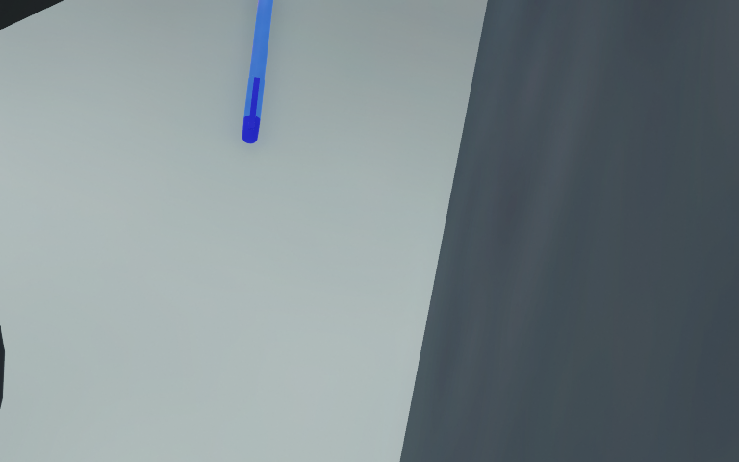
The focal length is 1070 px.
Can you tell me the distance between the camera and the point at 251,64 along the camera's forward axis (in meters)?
0.516

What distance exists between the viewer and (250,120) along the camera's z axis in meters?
0.500

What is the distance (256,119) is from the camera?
503mm

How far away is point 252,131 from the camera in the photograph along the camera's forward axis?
0.500 meters

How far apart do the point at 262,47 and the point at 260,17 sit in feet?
0.057

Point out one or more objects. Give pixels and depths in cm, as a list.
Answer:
- blue pen (262,54): 51.8 cm

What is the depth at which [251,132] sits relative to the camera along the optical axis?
49.9cm

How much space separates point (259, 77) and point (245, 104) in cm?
1.5

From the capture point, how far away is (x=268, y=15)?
52.8cm

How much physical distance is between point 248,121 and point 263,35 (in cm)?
4.9

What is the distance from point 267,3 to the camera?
530 millimetres

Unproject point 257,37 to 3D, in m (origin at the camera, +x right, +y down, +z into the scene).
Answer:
(-0.054, -0.094, 0.522)

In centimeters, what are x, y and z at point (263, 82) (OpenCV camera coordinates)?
(-5.1, -7.1, 51.3)

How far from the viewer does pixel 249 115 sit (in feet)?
1.644
